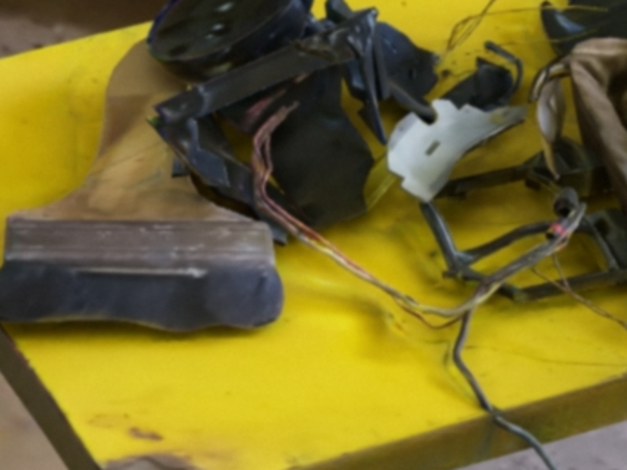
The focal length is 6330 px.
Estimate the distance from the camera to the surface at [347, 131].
I'd estimate 2.86 metres.
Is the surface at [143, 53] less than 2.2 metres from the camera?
nope
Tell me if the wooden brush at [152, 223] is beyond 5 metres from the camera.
nope
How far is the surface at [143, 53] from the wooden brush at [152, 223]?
~0.12 metres
